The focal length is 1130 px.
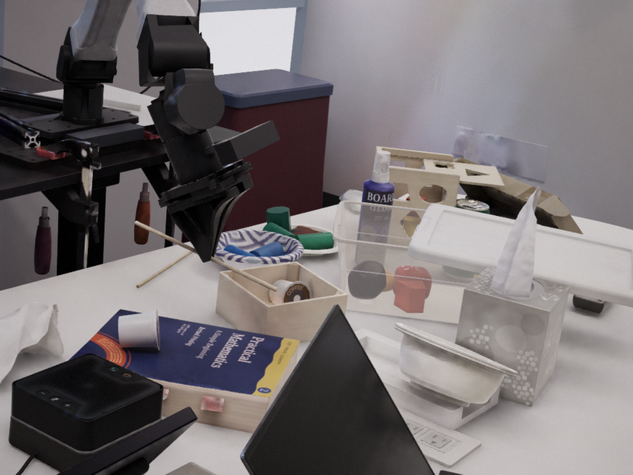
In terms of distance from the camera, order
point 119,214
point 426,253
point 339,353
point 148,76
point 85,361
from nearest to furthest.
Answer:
point 339,353 < point 85,361 < point 148,76 < point 426,253 < point 119,214

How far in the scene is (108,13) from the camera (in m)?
1.606

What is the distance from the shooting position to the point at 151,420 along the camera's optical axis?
3.943ft

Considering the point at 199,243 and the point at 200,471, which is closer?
the point at 200,471

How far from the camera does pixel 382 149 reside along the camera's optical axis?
2026 mm

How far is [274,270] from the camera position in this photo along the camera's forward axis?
5.327 ft

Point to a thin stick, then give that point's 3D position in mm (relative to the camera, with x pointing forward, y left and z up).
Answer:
(271, 286), at (1373, 55, -60)

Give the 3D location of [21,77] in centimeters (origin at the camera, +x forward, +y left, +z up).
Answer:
(224.7, 58.8, 31.9)

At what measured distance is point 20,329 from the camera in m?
1.345

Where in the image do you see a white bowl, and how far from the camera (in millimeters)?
[457,370], 1296 millimeters

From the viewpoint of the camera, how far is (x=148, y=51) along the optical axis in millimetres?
1336

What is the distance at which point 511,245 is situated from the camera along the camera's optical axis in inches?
56.15

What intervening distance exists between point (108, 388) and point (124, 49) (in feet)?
6.579

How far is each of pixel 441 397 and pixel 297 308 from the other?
26.8cm

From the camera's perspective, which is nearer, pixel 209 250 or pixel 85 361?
pixel 85 361

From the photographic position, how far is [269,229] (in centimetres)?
186.9

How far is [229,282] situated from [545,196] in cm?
63.7

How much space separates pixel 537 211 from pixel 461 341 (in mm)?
666

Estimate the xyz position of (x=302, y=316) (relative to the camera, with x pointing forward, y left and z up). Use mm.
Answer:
(1513, 19, -106)
